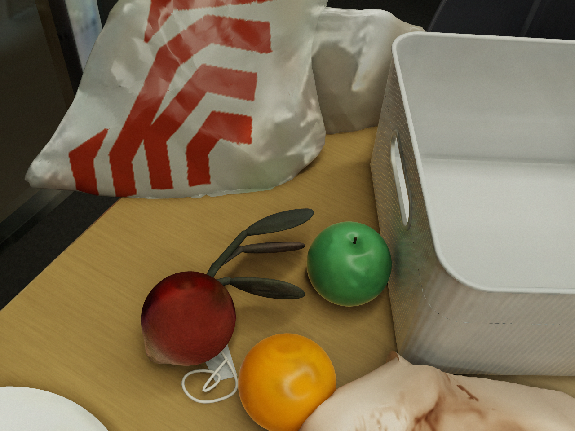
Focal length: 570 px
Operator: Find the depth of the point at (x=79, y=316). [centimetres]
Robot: The point at (x=79, y=316) is at a depth of 51 centimeters.
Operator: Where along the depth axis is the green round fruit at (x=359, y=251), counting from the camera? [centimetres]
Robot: The camera is separated from the green round fruit at (x=359, y=251) by 49 centimeters.
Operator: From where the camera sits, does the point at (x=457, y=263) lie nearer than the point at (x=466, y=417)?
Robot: no
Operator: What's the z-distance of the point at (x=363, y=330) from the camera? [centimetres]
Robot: From the lens, the point at (x=363, y=330) is about 53 centimeters away.
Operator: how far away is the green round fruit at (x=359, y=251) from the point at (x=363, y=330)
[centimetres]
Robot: The segment joining the point at (x=363, y=330) and the green round fruit at (x=359, y=251) has a length of 8 centimeters.
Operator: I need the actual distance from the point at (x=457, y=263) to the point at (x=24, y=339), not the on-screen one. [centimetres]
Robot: The straight-line distance between the point at (x=457, y=263) and the point at (x=24, y=339) is 42 centimeters.
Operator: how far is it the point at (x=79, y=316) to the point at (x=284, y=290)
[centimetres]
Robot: The distance separating the point at (x=79, y=316) and the point at (x=284, y=290) is roughly 19 centimeters.
